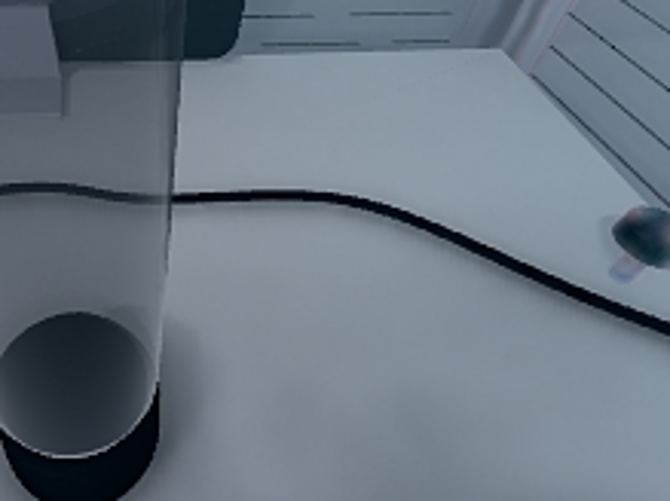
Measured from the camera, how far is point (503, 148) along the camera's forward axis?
43.2cm

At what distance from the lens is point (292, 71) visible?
437 mm

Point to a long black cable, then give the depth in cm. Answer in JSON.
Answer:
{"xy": [524, 270], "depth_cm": 36.0}

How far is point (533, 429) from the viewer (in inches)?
12.12

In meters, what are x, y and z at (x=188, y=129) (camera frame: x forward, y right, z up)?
(0.369, -0.091, 0.074)

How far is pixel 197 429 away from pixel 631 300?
22.2 cm

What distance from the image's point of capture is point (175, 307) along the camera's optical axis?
0.942 ft

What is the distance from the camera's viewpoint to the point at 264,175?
36.1 cm

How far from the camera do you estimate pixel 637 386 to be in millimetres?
339

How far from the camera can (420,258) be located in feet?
1.157

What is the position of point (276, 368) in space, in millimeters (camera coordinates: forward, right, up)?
(285, -31, -50)

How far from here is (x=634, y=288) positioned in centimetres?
37.9
